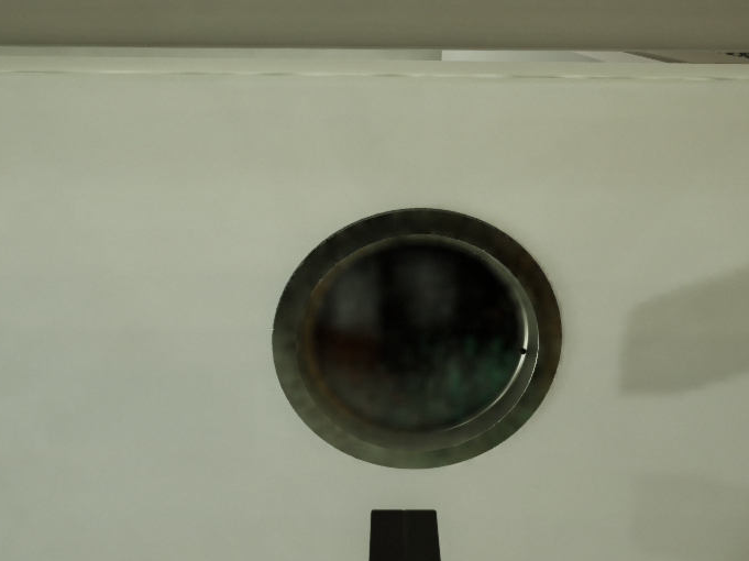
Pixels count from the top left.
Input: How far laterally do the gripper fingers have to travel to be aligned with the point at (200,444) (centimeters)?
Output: Approximately 4.6 cm to the left.
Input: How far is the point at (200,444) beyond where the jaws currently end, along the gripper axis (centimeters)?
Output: The point at (200,444) is 3.9 cm ahead.
